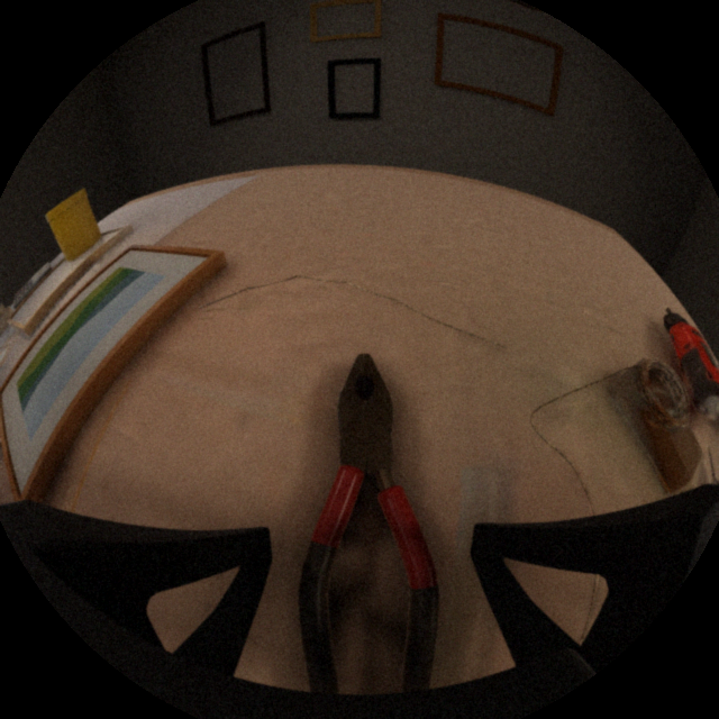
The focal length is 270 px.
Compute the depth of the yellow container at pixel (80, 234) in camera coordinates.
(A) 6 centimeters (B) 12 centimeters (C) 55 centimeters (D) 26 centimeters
(D) 26 centimeters

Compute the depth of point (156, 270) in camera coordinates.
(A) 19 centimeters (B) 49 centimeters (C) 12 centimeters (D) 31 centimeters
(A) 19 centimeters

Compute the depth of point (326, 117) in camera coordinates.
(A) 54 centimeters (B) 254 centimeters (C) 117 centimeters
(C) 117 centimeters

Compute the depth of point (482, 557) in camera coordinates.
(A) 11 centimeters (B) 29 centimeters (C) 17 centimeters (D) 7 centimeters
(D) 7 centimeters

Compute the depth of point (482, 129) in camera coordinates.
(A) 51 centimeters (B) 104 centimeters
(B) 104 centimeters

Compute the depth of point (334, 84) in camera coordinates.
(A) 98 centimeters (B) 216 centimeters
(A) 98 centimeters

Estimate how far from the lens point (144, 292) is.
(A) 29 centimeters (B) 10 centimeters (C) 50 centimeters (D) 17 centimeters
(D) 17 centimeters

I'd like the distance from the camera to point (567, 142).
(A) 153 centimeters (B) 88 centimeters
(B) 88 centimeters

